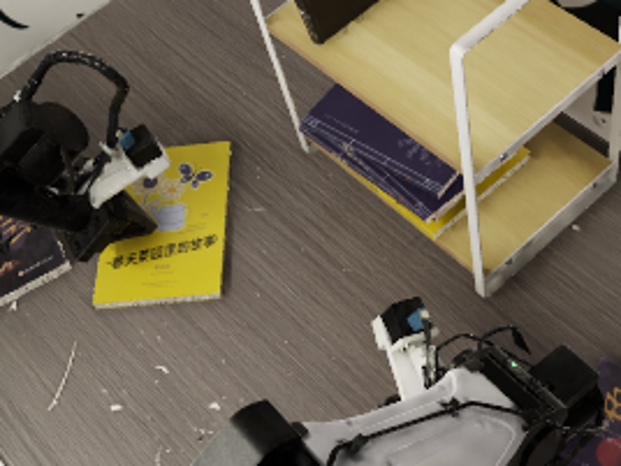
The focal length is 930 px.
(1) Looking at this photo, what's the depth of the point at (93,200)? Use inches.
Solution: 38 inches
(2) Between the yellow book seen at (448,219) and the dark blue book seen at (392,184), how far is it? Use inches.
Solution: 3 inches
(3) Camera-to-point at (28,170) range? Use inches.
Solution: 35 inches
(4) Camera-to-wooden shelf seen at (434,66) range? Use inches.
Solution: 34 inches
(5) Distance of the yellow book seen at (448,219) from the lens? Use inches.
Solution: 38 inches
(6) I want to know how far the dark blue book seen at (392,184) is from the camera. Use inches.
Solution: 38 inches
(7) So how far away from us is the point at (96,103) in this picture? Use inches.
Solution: 48 inches
